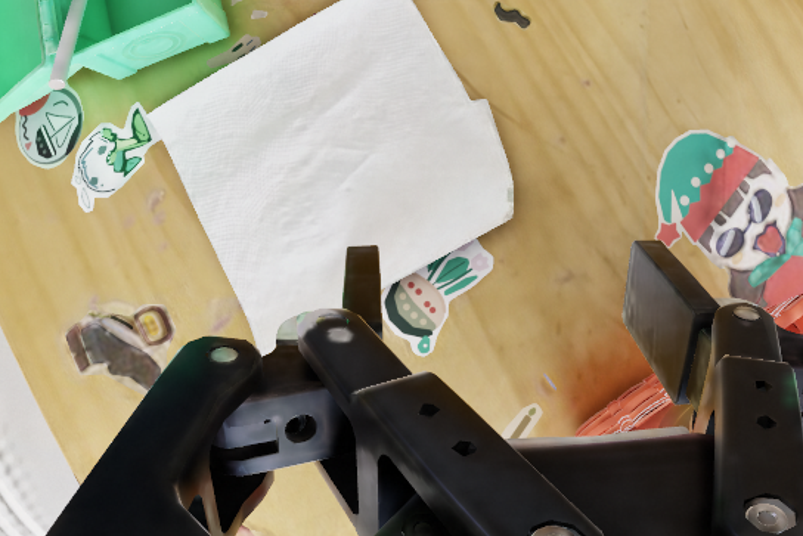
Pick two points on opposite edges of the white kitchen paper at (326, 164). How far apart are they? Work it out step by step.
Actual size ~ 15.2 cm
Opposite edges: (206, 231), (463, 88)
Size in the image = sqrt((463 - 206)**2 + (231 - 88)**2) = 294 px
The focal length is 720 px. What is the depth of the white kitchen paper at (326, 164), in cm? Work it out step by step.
Distance = focal length * actual size / size in the image = 720 * 15.2 / 294 = 37.2 cm
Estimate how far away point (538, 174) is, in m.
0.35
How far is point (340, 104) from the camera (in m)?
0.37
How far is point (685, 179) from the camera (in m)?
0.34
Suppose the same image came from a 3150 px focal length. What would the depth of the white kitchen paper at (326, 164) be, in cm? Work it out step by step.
Distance = focal length * actual size / size in the image = 3150 * 15.2 / 294 = 162.9 cm
